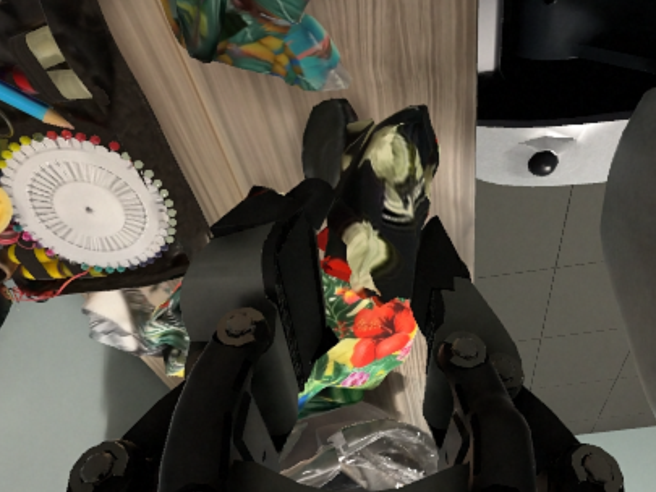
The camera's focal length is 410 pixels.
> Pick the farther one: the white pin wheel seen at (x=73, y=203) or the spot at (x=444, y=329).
the white pin wheel seen at (x=73, y=203)
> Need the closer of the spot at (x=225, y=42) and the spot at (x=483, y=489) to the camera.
The spot at (x=483, y=489), it seems.
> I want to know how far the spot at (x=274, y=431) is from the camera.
Approximately 105 mm.
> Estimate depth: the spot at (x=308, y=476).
About 310 mm from the camera.
